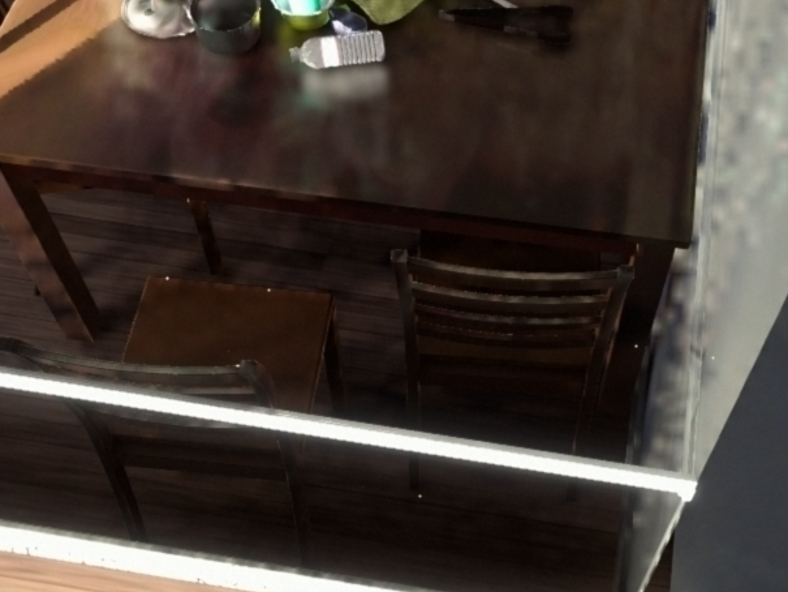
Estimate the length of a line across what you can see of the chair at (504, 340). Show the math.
True span ≈ 41.5 cm
Opposite edges: (402, 325), (604, 356)
Span in the image = √((604 − 402)² + (356 − 325)²) = 204 px
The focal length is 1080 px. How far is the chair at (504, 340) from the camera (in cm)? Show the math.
Depth = focal length × true span ÷ span in the image = 1080 × 41.5 ÷ 204 = 219.7 cm
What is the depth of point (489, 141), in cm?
221.5
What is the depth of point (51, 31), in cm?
232.3
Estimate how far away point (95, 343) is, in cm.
281.1
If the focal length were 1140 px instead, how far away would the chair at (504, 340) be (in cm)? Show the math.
Depth = focal length × true span ÷ span in the image = 1140 × 41.5 ÷ 204 = 231.9 cm
